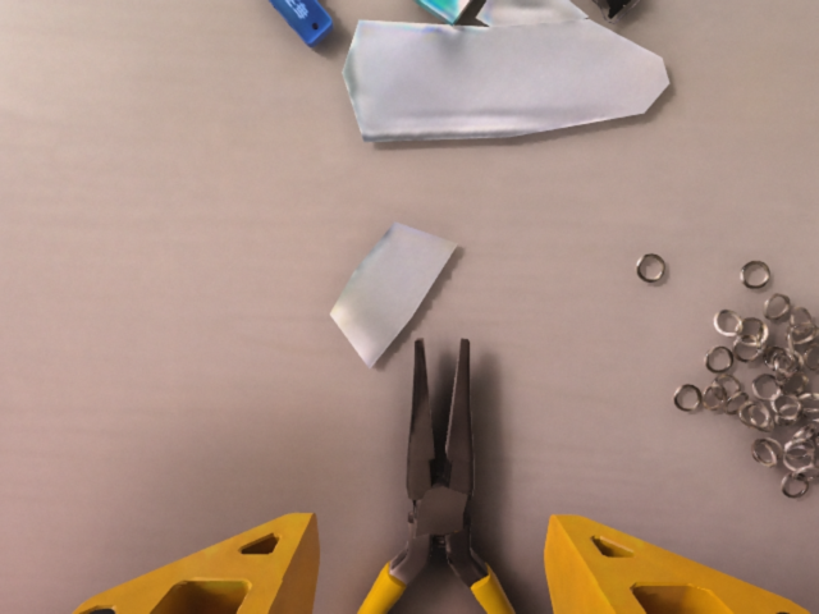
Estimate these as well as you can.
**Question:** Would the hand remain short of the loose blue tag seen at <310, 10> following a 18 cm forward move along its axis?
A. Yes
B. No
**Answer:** B.

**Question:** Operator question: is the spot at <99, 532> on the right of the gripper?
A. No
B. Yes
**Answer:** A.

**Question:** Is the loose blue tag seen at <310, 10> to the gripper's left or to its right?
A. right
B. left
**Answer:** B.

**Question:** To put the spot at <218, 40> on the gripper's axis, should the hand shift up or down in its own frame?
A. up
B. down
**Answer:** A.

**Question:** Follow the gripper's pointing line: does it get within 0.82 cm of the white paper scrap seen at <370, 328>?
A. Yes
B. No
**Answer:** B.

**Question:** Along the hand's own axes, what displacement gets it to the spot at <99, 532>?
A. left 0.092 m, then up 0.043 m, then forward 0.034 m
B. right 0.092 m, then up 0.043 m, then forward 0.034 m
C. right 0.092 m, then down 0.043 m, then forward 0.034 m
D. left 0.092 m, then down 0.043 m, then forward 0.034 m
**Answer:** D.

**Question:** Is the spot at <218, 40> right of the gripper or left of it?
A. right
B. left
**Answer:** B.

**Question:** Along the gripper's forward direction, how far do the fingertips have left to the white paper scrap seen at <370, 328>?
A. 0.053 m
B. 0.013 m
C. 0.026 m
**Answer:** A.

